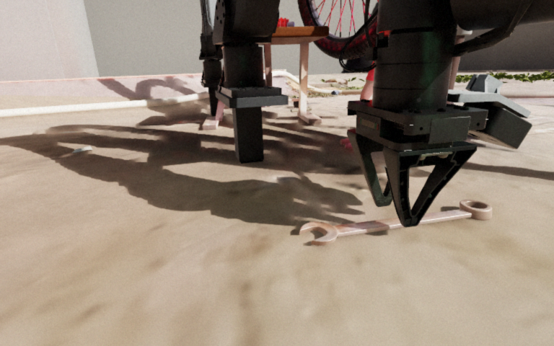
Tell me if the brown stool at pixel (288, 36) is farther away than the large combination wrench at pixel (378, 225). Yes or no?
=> Yes.
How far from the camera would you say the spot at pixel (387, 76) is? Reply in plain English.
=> The estimated depth of the spot at pixel (387, 76) from the camera is 23.5 cm.
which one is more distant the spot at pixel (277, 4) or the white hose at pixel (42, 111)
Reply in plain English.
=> Of the spot at pixel (277, 4) and the white hose at pixel (42, 111), the more remote from the camera is the white hose at pixel (42, 111).
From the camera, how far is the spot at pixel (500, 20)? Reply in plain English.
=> From the look of it, the spot at pixel (500, 20) is 18.0 cm from the camera.
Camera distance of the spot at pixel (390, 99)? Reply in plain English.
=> The spot at pixel (390, 99) sits 23.7 cm from the camera.
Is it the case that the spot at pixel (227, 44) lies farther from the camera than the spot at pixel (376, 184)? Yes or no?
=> Yes.
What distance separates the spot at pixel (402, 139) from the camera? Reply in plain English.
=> Seen from the camera, the spot at pixel (402, 139) lies at a depth of 22.9 cm.
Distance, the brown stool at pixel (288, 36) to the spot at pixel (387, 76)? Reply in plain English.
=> The estimated distance from the spot at pixel (387, 76) to the brown stool at pixel (288, 36) is 51.3 cm.
